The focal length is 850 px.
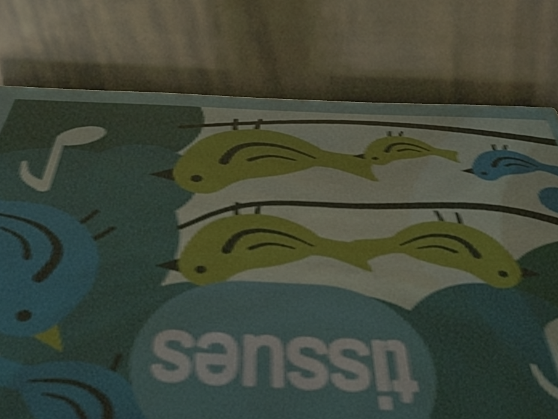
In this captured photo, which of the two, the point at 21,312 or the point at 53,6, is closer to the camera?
the point at 21,312

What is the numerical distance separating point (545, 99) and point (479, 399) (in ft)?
0.270

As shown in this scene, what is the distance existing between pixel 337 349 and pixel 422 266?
0.067 ft

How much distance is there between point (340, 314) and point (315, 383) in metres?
0.012

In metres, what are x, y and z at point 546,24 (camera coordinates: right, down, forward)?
(0.050, -0.035, 0.159)

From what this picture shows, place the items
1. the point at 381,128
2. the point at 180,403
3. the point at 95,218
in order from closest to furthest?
the point at 180,403 < the point at 95,218 < the point at 381,128

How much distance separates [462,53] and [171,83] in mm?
57

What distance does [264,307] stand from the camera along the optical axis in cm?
11.7

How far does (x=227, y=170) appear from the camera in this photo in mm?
139

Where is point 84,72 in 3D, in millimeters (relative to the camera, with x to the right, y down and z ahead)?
(-39, -27, 167)

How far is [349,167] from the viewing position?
0.467ft

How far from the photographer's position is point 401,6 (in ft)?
0.515

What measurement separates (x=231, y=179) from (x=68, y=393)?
4.7 cm

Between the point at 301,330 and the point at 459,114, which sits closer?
the point at 301,330

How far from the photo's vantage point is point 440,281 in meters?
0.123

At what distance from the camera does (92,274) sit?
0.119 meters

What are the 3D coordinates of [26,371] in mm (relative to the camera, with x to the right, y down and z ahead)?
(-32, 20, 106)

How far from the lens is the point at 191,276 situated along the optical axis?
0.120 m

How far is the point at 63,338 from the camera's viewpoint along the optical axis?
0.363 feet

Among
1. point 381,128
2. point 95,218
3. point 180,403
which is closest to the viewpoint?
point 180,403

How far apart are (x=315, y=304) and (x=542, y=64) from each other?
0.254 ft

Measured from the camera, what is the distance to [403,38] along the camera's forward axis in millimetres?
161

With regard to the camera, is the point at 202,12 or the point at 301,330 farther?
the point at 202,12
